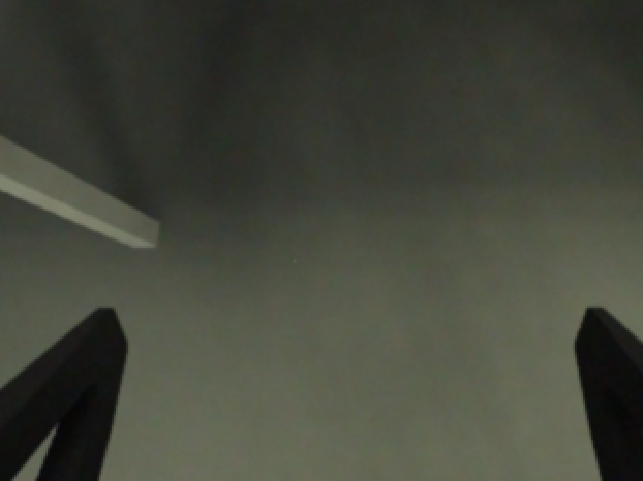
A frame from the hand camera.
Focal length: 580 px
Q1. What is the depth value of the surface at (x=23, y=207), in inches?
A1. 41.1

Q2. The surface at (x=511, y=479) and the surface at (x=112, y=42): how much farther off is the second one, in inches?
A2. 13.1

Q3. From this vantage point, how far off is the surface at (x=462, y=221), in inches?
A3. 33.4

Q4. Which of the surface at (x=40, y=19) and the surface at (x=460, y=69) is at the front, depth-wise?
A4. surface at (x=460, y=69)

Q5. how far away is the surface at (x=213, y=327) from the camera in this shot
(in inches)
A5. 35.7

Q6. How far is the surface at (x=112, y=42) to the surface at (x=460, y=69), in inches?
A6. 25.6

